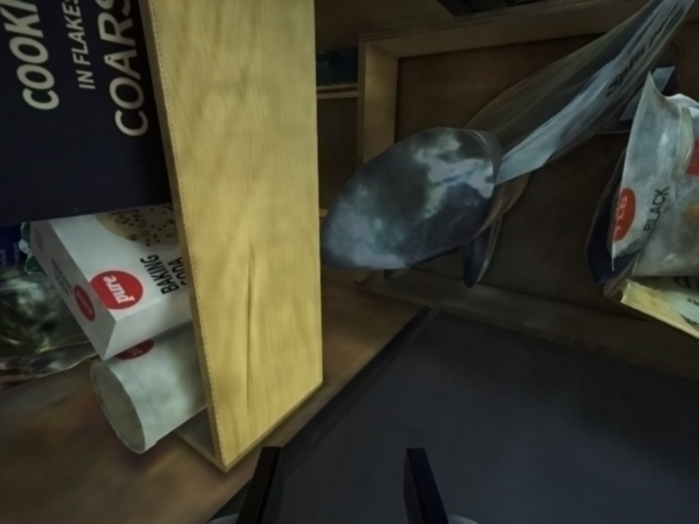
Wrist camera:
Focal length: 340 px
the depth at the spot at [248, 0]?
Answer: 17.2 cm.
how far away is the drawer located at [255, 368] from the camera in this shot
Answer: 22.9 cm.
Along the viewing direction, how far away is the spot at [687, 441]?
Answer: 28.6 cm.
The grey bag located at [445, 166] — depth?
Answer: 27.3 cm.
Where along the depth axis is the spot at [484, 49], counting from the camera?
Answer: 41.9 cm.
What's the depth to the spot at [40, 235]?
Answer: 20.1 cm.
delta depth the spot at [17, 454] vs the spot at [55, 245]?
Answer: 6.0 cm.
